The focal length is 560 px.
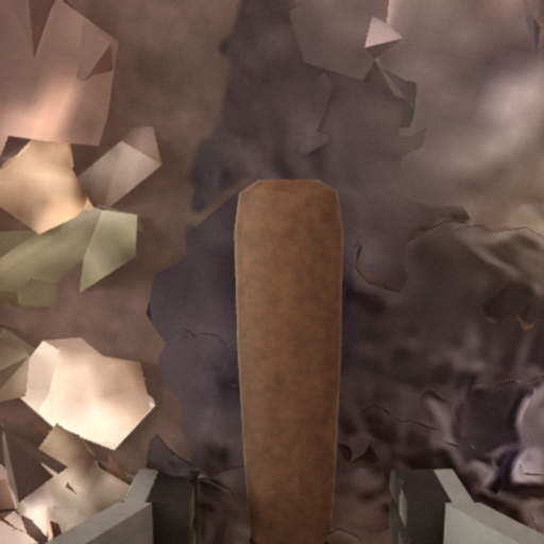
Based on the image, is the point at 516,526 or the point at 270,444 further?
the point at 270,444

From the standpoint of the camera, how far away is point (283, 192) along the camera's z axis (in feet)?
0.407

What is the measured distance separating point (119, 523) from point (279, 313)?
2.12 inches

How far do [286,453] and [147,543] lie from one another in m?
0.036

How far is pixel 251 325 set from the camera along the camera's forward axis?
12.9cm

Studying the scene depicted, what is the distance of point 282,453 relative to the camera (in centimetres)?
13.1

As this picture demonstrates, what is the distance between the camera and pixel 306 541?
0.135 meters

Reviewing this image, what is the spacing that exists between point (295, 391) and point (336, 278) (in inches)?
1.08

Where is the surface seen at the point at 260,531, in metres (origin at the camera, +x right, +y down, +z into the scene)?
(-0.003, 0.063, 0.137)

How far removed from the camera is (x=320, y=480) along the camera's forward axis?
134mm

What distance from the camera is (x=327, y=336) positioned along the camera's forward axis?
0.130 m

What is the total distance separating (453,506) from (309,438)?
0.034m

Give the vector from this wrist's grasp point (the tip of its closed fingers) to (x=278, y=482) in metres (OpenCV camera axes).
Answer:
(-0.004, -0.006, -0.009)

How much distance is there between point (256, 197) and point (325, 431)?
5.7 centimetres

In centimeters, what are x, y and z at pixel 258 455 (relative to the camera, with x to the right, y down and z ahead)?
(-0.3, 4.3, 13.3)

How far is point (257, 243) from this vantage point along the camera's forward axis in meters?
0.126

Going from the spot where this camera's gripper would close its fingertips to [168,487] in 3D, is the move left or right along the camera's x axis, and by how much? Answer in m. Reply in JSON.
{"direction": "left", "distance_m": 0.029}

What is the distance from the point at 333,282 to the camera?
0.423 feet

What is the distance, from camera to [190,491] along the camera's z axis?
0.126 metres

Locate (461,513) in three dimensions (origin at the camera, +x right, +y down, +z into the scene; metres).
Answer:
(0.039, 0.050, 0.117)

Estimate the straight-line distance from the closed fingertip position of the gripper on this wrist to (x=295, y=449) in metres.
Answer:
0.017

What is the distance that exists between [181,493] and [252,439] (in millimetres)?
20

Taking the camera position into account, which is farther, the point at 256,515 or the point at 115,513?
the point at 256,515
